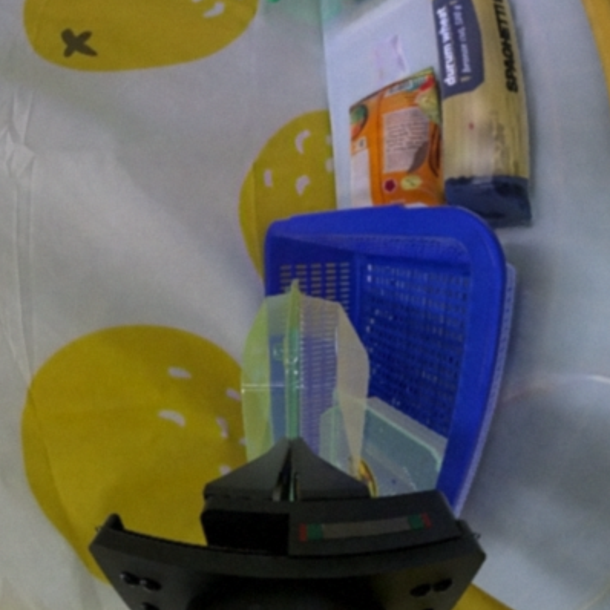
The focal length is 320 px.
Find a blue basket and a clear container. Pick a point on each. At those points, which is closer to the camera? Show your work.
Blue basket: at (474, 244), depth ≈ 12.7 cm
Clear container: at (325, 400), depth ≈ 15.6 cm
Comparison: 12.7 < 15.6
Closer to the camera: blue basket
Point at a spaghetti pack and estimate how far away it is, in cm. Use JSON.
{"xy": [474, 172], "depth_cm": 18.2}
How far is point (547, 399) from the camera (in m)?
0.177
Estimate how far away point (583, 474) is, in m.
0.140
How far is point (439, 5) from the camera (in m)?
0.165
